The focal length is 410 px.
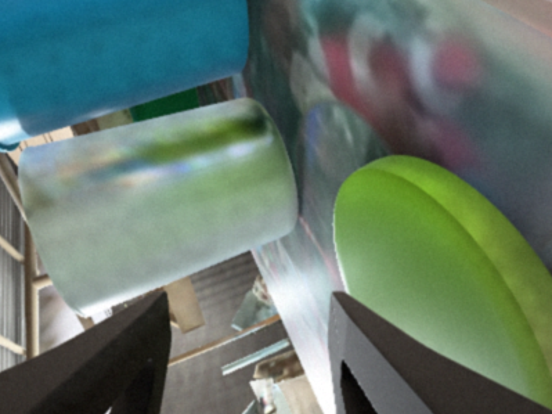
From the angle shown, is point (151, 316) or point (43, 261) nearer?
point (151, 316)

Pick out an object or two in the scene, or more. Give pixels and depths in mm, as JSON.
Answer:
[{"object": "white tub", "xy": [121, 234], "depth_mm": 260}]

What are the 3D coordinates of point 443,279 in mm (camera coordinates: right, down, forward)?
(57, 24, 143)

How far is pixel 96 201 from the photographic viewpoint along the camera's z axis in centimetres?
25.5

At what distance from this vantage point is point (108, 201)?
257 millimetres

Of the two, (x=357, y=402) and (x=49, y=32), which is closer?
(x=357, y=402)

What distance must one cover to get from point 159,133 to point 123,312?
0.23 meters

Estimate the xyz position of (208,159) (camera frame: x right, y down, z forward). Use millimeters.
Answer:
(-47, -32, 277)

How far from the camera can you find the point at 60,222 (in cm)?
24.9

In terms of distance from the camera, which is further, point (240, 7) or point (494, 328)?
point (240, 7)

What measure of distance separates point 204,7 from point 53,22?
9.2 centimetres

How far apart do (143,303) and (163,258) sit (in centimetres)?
20.9

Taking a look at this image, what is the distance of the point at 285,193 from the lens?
295 mm

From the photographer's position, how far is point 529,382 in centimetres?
12.0

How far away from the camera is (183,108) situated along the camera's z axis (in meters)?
0.61

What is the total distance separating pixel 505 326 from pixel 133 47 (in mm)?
253

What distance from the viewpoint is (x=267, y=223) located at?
0.30m

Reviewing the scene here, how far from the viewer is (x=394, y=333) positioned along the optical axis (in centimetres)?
6.3
